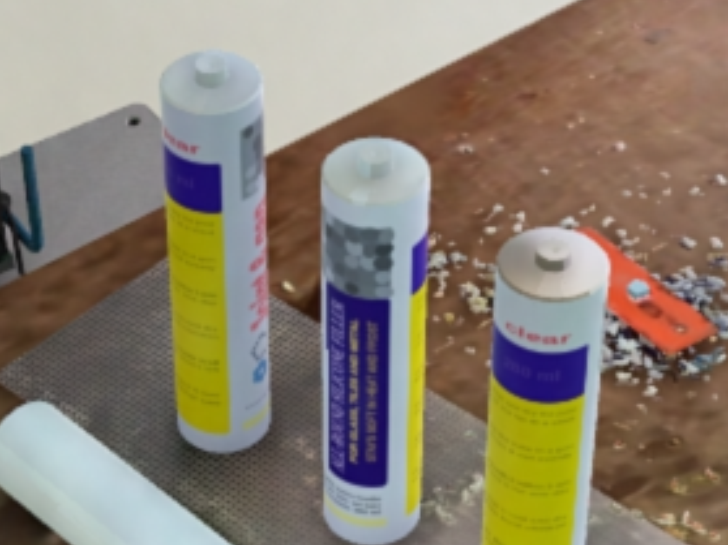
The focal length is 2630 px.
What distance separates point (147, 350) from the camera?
4.496 ft

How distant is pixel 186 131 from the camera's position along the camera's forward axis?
1.183m

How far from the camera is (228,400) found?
129.1cm

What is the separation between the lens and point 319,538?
4.173 feet

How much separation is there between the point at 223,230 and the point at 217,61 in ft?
0.272

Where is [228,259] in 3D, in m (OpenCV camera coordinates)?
(-0.064, -0.006, 1.231)

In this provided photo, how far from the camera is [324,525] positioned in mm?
1278

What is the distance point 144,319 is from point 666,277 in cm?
27.9

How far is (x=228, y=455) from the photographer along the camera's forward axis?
131.4 centimetres

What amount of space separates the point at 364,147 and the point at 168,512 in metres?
0.209

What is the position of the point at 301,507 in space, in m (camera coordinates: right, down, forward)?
(-0.031, 0.115, 1.287)

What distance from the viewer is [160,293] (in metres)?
1.403

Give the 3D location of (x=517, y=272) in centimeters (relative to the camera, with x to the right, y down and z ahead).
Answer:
(6.4, 0.0, 109.2)

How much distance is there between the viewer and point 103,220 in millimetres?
2106

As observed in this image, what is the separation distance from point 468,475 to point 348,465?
8.9 cm

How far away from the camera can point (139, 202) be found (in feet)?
6.962
